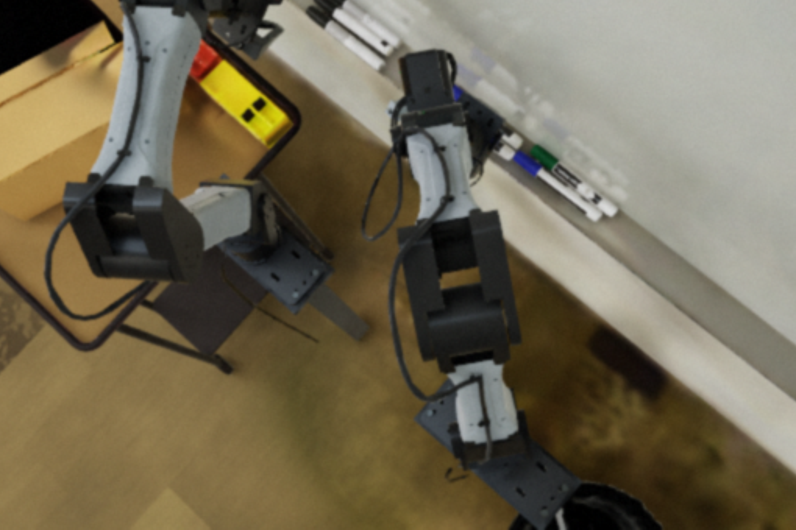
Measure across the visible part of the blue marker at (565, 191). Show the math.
Real span ≈ 10.0 cm
Edges: (538, 171), (599, 217)
Apparent span = √((599 - 538)² + (217 - 171)²) = 76 px
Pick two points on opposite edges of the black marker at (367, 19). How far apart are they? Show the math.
Real span ≈ 10.2 cm
Edges: (344, 2), (400, 44)
Apparent span = √((400 - 344)² + (44 - 2)²) = 70 px
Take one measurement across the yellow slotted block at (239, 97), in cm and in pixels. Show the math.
Real span ≈ 14.3 cm
Edges: (210, 72), (282, 135)
Apparent span = √((282 - 210)² + (135 - 72)²) = 96 px
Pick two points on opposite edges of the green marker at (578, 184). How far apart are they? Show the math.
Real span ≈ 10.1 cm
Edges: (554, 165), (614, 213)
Apparent span = √((614 - 554)² + (213 - 165)²) = 77 px
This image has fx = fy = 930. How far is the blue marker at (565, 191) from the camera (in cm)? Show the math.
Depth = focal length · real span / apparent span = 930 · 10.0 / 76 = 122.4 cm
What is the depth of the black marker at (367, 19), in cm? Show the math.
Depth = focal length · real span / apparent span = 930 · 10.2 / 70 = 135.5 cm
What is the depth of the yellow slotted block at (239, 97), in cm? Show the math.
Depth = focal length · real span / apparent span = 930 · 14.3 / 96 = 138.5 cm
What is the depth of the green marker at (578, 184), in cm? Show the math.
Depth = focal length · real span / apparent span = 930 · 10.1 / 77 = 122.0 cm
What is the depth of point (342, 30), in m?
1.304
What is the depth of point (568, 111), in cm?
106.7
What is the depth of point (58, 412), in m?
2.053
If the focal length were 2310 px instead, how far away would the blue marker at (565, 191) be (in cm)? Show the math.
Depth = focal length · real span / apparent span = 2310 · 10.0 / 76 = 303.9 cm
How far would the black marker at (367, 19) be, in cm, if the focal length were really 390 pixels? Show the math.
Depth = focal length · real span / apparent span = 390 · 10.2 / 70 = 56.8 cm
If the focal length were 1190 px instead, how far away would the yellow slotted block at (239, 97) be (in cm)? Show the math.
Depth = focal length · real span / apparent span = 1190 · 14.3 / 96 = 177.3 cm
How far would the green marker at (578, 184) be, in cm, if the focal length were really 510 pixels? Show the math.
Depth = focal length · real span / apparent span = 510 · 10.1 / 77 = 66.9 cm
